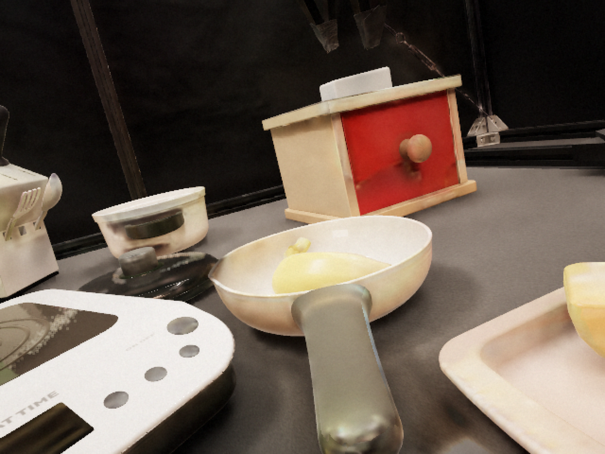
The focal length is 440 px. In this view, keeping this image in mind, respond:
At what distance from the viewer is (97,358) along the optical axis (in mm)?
151

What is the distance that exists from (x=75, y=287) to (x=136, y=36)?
355 millimetres

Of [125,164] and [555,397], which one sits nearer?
[555,397]

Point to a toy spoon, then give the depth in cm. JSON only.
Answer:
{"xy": [52, 186], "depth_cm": 42.8}

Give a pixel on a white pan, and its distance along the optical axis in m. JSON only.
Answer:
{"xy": [342, 328], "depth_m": 0.127}

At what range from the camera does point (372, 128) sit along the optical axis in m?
0.37

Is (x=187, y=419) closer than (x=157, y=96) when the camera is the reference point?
Yes

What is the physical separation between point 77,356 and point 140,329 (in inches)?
0.89

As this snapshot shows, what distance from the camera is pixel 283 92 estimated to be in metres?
0.66

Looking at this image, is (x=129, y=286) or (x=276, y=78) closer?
(x=129, y=286)

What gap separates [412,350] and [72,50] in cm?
57.9

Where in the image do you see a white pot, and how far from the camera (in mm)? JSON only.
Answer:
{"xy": [175, 216], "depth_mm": 407}

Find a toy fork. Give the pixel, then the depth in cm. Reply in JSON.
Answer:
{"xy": [32, 198], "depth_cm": 40.0}

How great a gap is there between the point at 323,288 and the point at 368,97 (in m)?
0.23

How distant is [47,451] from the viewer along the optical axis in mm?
116

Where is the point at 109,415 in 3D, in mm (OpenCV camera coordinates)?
(-56, 55, 128)

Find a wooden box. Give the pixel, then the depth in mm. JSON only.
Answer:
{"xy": [335, 159], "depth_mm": 369}

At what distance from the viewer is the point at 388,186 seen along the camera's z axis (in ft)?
1.27

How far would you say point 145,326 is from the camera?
0.554ft

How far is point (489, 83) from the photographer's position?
2.478 feet

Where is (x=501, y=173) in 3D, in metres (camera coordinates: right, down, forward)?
(0.220, -0.059, 0.486)

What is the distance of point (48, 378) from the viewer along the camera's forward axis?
142mm
